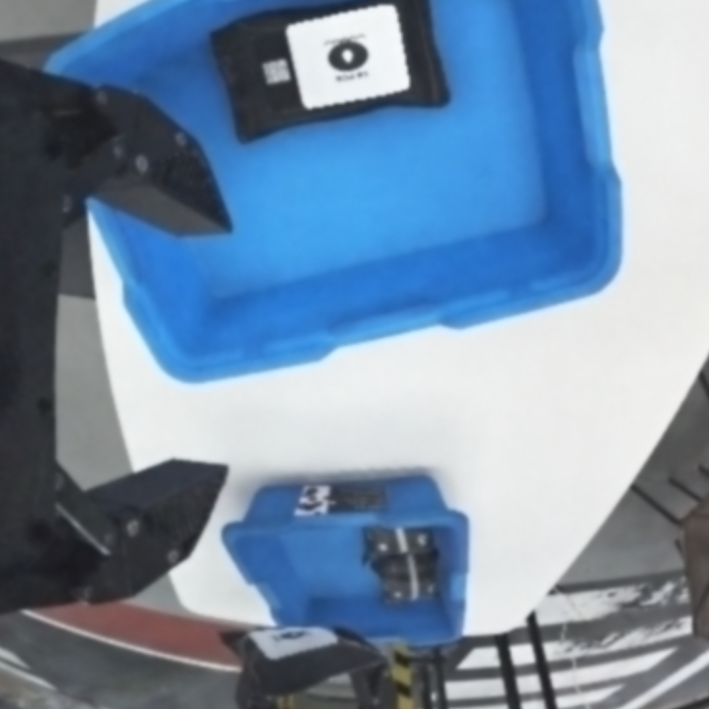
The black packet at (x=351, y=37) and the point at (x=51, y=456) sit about 25.9 centimeters from each other.
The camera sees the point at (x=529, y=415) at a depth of 44.4 centimeters.
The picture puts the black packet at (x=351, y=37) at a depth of 23.4 centimeters.
